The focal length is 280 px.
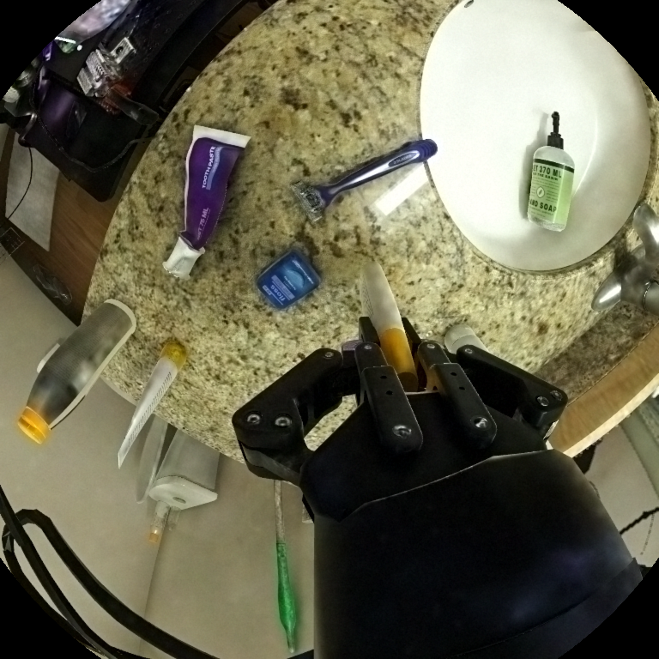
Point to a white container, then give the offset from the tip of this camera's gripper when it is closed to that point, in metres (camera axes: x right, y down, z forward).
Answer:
[152,387], offset (-0.221, 0.061, 0.076)

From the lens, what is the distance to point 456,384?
0.090 m

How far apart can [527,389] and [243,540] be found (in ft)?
2.668

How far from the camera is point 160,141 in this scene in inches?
7.01

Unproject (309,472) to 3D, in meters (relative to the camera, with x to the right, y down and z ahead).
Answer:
(-0.005, 0.039, 0.068)

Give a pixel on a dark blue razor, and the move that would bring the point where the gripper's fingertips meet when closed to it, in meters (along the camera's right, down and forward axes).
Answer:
[426,149], offset (0.044, -0.145, 0.009)

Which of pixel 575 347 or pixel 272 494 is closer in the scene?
pixel 575 347

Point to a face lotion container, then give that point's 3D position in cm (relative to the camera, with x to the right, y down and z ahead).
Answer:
[378,298], at (2.9, -1.8, 15.9)

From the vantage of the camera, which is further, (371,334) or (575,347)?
(575,347)

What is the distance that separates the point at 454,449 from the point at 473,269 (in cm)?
23.4

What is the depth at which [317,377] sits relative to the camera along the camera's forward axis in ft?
0.352

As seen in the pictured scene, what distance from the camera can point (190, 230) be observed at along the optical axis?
22.0 centimetres

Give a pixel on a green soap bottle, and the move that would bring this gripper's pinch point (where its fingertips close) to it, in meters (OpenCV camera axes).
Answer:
(548, 190), offset (0.277, -0.198, 0.097)

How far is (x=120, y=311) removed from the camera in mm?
264

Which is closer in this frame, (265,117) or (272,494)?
(265,117)

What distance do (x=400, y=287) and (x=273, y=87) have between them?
0.220 meters

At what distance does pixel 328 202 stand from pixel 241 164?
0.084 metres

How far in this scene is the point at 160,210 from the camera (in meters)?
0.218

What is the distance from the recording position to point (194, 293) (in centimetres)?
27.2

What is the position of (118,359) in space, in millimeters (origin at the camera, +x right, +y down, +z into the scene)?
(-320, 45, 333)

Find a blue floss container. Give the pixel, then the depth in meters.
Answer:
[281, 276], 0.243 meters

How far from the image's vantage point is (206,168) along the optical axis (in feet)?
0.618

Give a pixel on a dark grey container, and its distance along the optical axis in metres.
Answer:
[87, 361], 0.204 metres
